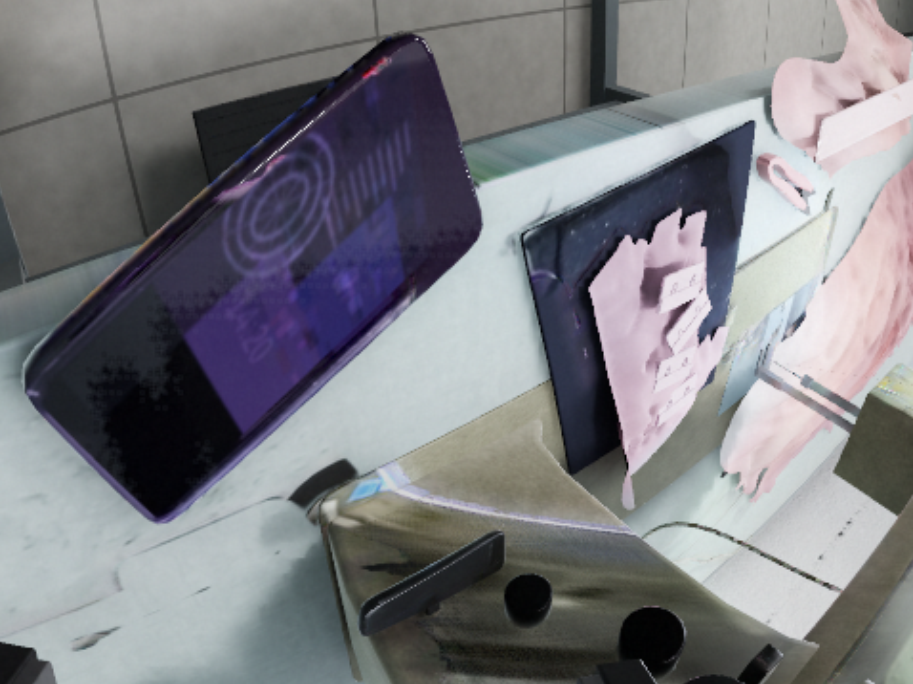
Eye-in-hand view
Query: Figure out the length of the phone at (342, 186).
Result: 15.6 centimetres
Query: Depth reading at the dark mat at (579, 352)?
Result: 31.3 centimetres
